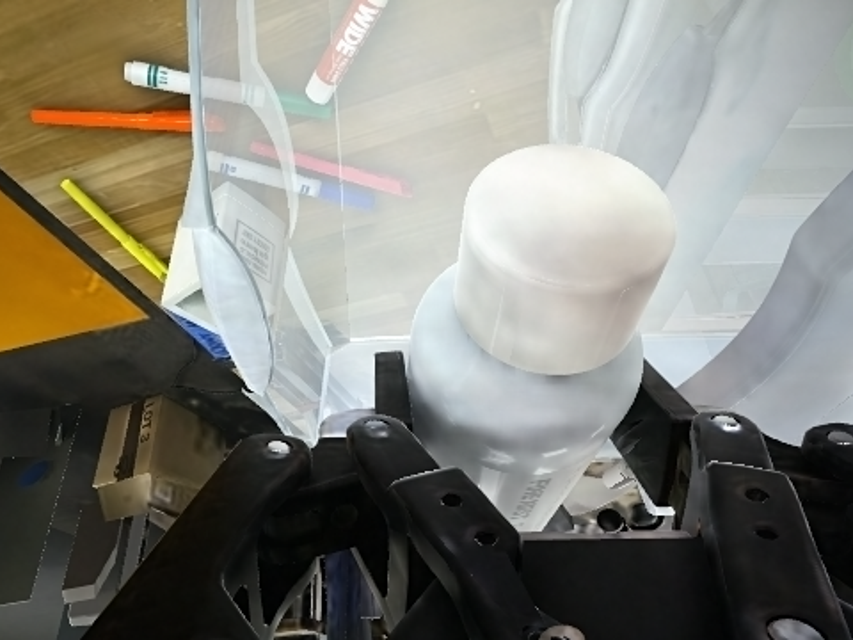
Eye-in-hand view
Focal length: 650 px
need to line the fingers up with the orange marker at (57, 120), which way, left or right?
Left
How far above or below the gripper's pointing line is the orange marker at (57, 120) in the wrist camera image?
Up: 4.3 cm
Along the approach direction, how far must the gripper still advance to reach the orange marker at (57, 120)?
33.7 cm
